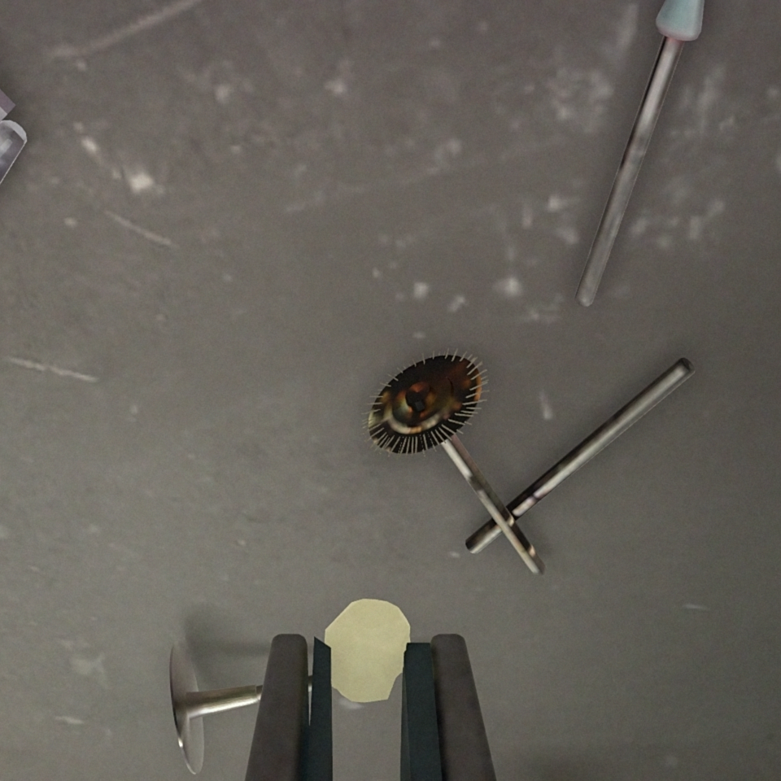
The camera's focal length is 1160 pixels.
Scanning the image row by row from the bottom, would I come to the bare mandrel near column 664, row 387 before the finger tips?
No.
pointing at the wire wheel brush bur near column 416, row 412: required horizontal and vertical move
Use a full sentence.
To face the wire wheel brush bur near column 416, row 412 head-on, the hand should translate 7 mm to the right and 23 mm up.
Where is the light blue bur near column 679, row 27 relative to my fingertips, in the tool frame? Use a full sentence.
Move 34 mm to the right, 73 mm up and 27 mm forward.
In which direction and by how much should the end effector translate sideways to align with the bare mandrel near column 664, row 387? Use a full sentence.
To line the gripper up with the bare mandrel near column 664, row 387, it needs to move 40 mm to the right.
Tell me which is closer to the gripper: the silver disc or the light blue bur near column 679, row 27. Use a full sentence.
In the comparison of the silver disc and the light blue bur near column 679, row 27, the gripper's nearest is the silver disc.
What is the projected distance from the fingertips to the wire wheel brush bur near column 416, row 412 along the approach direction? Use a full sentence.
Moving straight along its axis, the tool tip reaches the level of the wire wheel brush bur near column 416, row 412 after 31 mm.
